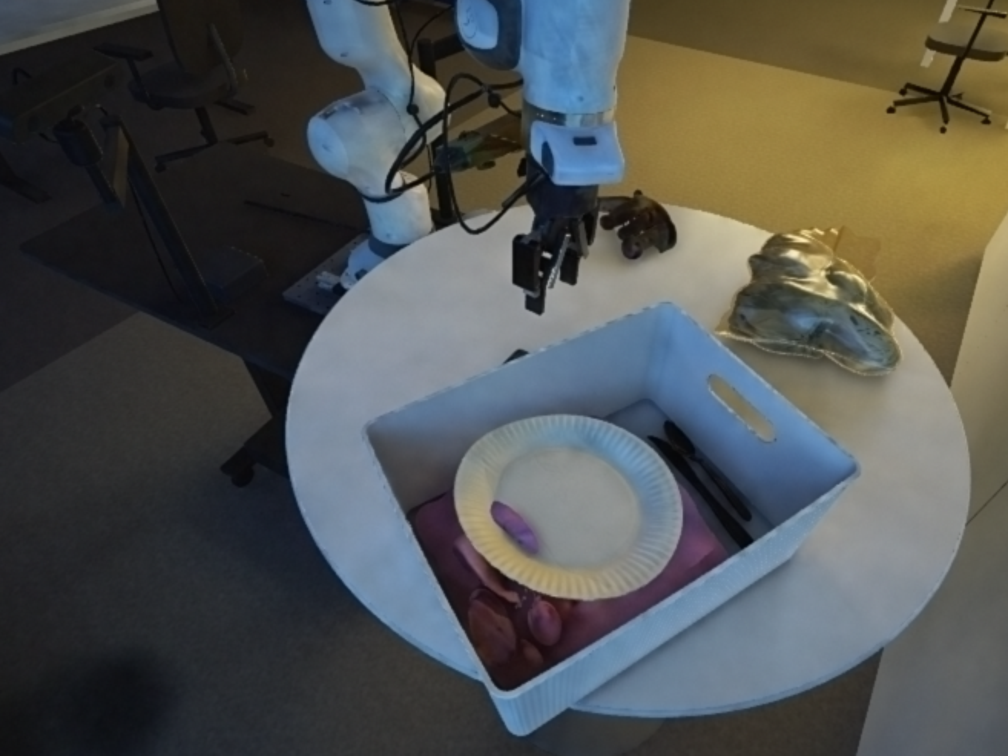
camera to the black plastic spoon distance pls
Give it in centimetres. Leave out the unit. -> 77.6
What's the actual width of the white plate seen at (616, 540), in centimetres? Leave out the unit. -> 22.0
What is the distance between the camera and the black plastic knife, in centimetres? Leave out the unit. -> 69.5
In this image, which is closer: the white plate seen at (616, 540) or the white basket seen at (651, 356)? -> white plate
